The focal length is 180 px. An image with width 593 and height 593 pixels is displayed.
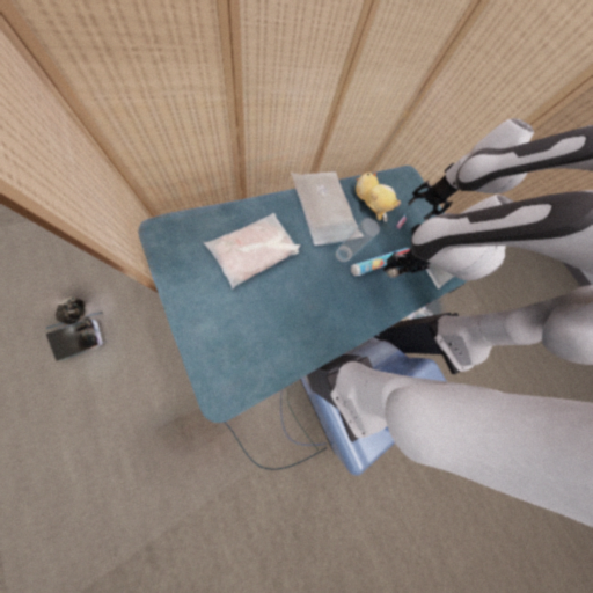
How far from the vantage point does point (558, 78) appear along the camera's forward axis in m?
0.662

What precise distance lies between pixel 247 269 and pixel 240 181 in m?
0.695

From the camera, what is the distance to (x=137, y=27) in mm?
459

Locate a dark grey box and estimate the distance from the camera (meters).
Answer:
(67, 338), 1.014 meters

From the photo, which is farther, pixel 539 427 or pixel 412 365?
pixel 412 365

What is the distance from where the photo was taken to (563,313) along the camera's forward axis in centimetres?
44.2

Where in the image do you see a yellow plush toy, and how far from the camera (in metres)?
[374,195], 0.750 metres

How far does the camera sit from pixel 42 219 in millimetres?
301

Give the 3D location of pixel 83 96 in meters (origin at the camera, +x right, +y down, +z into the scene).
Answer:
(-0.610, -0.573, 0.514)

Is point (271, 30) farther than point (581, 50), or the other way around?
point (581, 50)

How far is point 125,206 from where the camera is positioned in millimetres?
667

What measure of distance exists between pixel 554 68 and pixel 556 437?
129.2cm

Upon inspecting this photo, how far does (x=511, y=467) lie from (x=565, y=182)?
1354mm

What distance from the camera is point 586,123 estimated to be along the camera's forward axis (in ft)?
2.233

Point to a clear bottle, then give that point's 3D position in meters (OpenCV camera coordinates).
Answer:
(368, 233), at (0.225, -0.197, 0.558)

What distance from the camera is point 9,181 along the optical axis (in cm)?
27.3

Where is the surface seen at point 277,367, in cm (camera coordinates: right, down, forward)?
(-6.1, 22.7, 57.2)

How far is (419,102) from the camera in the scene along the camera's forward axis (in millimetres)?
973

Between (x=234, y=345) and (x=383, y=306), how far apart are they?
23.02 inches

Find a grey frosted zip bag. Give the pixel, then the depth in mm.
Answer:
(326, 206), 768 mm
